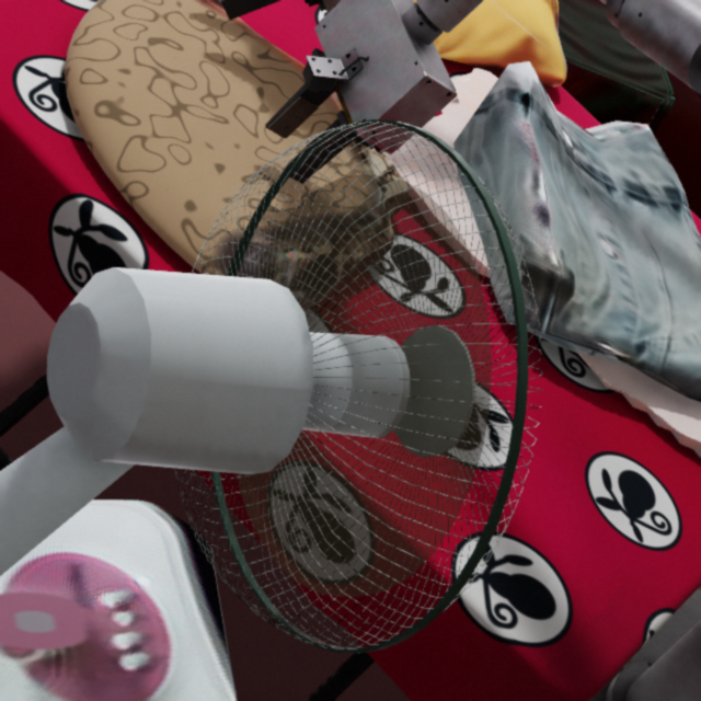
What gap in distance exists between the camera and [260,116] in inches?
68.20

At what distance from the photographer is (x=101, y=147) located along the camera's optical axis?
160.3cm

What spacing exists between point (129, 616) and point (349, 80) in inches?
20.63

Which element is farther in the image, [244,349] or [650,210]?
[650,210]

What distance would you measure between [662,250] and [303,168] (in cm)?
46.5

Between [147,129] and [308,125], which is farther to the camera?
[308,125]

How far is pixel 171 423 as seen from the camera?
3.390ft

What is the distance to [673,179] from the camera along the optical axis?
1977mm

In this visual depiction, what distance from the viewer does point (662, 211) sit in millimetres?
1937

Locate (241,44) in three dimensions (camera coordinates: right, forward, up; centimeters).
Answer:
(-11.0, 180.0, 30.9)

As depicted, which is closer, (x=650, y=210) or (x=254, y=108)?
(x=254, y=108)

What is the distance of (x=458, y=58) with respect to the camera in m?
2.093

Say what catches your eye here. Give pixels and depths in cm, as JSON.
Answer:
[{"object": "electric fan", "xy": [146, 377], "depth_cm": 101.5}]

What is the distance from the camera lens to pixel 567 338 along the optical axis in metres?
1.744

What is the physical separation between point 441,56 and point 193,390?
1133 millimetres

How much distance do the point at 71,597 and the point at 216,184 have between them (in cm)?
44.7

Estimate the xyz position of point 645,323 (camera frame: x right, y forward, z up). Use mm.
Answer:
(295, 1783, 27)

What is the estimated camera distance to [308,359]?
3.526 feet
